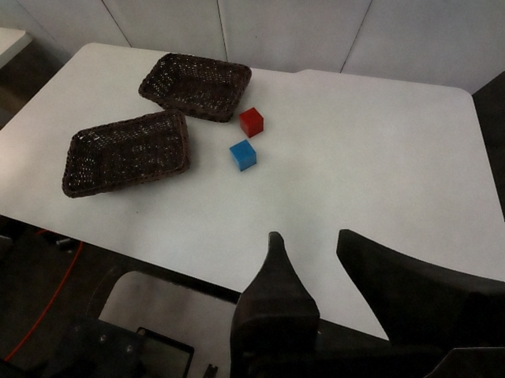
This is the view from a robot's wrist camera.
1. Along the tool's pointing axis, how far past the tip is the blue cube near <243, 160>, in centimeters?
29.5cm
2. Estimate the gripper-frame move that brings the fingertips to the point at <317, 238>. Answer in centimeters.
right by 11.0cm, down by 14.2cm and forward by 21.6cm
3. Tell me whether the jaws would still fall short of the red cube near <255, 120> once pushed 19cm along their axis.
yes
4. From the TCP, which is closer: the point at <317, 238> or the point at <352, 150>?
the point at <317, 238>
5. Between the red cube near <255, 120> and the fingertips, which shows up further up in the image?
the red cube near <255, 120>
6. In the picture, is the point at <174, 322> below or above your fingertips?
below
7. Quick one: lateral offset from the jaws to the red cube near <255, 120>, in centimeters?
left by 2.5cm
